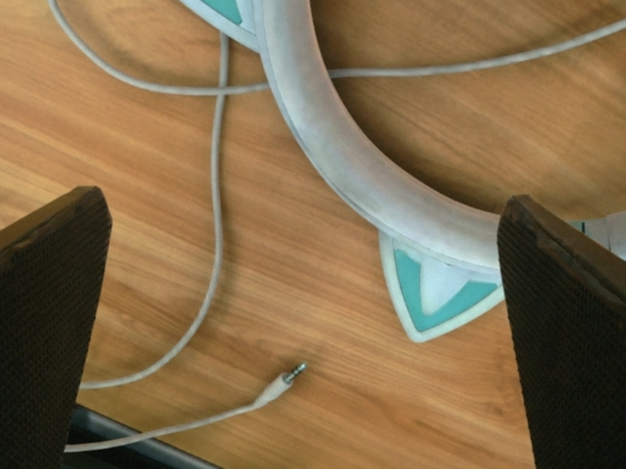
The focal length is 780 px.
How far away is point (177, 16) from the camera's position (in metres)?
0.269

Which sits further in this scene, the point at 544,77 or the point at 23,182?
the point at 23,182

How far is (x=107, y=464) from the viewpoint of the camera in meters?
0.356

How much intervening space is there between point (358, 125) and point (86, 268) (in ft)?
0.517

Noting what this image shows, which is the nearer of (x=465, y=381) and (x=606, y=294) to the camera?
(x=606, y=294)

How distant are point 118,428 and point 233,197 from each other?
0.443 ft

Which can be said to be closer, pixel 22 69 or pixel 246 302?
pixel 22 69

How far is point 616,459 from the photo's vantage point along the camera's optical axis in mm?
94

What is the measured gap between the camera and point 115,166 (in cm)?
29.9

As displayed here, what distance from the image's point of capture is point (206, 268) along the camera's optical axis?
1.040 feet

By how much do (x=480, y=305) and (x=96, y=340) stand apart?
0.169 metres

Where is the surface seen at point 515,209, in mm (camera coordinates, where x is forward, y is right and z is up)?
(139, 37, 5)

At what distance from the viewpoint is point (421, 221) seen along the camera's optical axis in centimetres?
26.2

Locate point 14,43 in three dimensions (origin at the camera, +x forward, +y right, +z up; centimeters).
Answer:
(28.1, -10.7, 6.8)

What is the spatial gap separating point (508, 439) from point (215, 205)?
0.545 feet

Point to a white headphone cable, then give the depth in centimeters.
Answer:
(224,57), 27.0 centimeters

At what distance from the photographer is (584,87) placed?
0.264m

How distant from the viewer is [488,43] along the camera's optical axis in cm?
26.1
